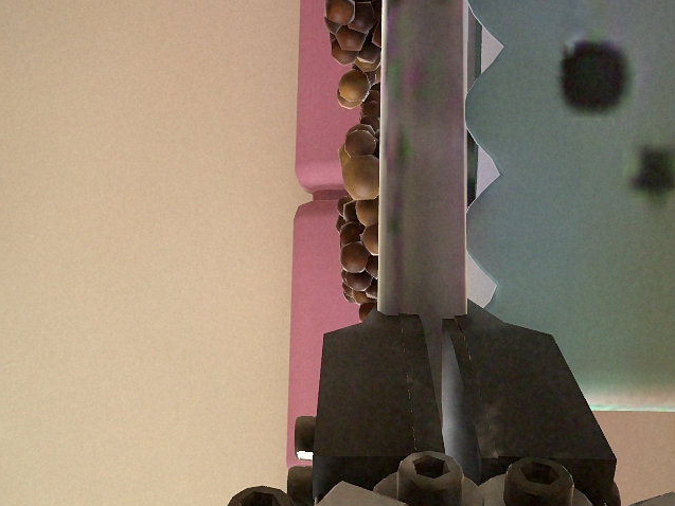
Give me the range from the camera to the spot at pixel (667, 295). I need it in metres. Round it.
0.15
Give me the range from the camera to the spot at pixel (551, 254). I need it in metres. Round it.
0.15
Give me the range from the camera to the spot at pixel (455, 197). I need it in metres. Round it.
0.11
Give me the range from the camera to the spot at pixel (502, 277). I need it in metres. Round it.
0.15
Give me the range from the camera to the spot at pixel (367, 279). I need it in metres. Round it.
0.18
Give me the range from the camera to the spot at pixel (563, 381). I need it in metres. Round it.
0.09
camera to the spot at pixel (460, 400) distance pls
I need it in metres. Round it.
0.09
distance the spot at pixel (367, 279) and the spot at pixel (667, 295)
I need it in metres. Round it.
0.07
